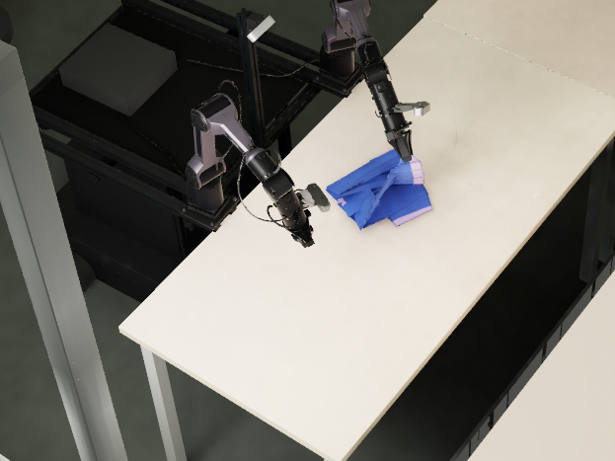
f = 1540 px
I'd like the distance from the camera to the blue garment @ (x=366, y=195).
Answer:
Approximately 13.6 feet.
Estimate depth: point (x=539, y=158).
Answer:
About 13.9 feet from the camera.
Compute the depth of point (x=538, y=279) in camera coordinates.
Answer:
I'd estimate 16.1 feet.
